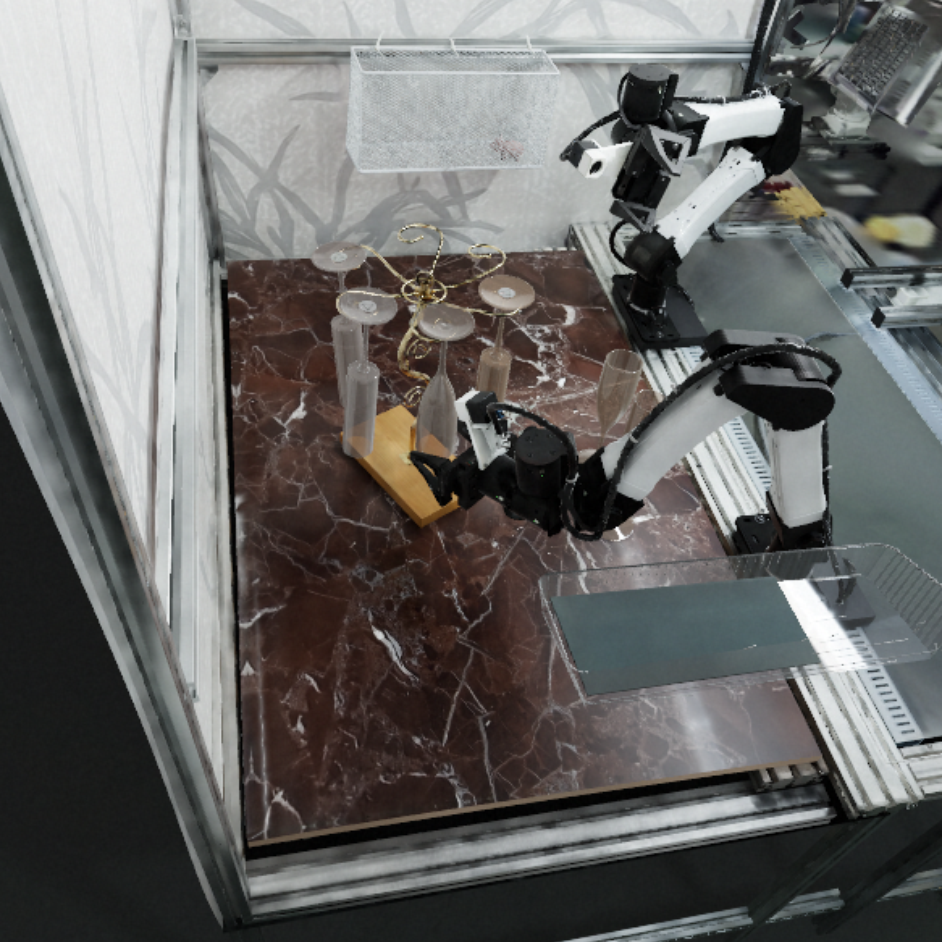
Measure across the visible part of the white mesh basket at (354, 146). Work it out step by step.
Actual span ≈ 34.8 cm
Edge pixels: (349, 101), (553, 107)
Span in pixels = √((553 - 349)² + (107 - 101)²) = 204 px
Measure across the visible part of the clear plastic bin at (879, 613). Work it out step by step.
Actual span ≈ 12.1 cm
Edge pixels: (749, 554), (760, 683)
Span in pixels = √((760 - 749)² + (683 - 554)²) = 129 px
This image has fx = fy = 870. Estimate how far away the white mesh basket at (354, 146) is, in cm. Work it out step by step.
Depth = focal length · actual span / span in pixels = 870 · 34.8 / 204 = 148.4 cm
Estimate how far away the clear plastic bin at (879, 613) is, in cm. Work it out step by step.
Depth = focal length · actual span / span in pixels = 870 · 12.1 / 129 = 81.6 cm
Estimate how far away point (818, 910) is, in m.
1.548
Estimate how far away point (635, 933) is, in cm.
149.8
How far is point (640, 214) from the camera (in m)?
1.266
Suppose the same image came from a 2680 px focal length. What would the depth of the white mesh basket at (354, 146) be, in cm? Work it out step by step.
Depth = focal length · actual span / span in pixels = 2680 · 34.8 / 204 = 457.2 cm
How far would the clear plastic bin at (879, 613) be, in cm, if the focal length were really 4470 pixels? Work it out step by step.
Depth = focal length · actual span / span in pixels = 4470 · 12.1 / 129 = 419.3 cm
